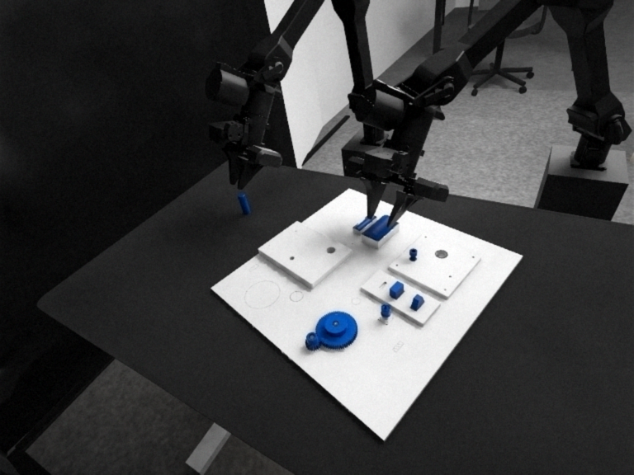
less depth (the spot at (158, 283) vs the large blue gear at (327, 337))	the large blue gear at (327, 337)
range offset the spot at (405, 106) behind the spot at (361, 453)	6 in
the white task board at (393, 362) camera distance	19 in
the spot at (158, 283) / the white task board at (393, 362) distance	18 in
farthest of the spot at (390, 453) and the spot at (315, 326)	the spot at (315, 326)
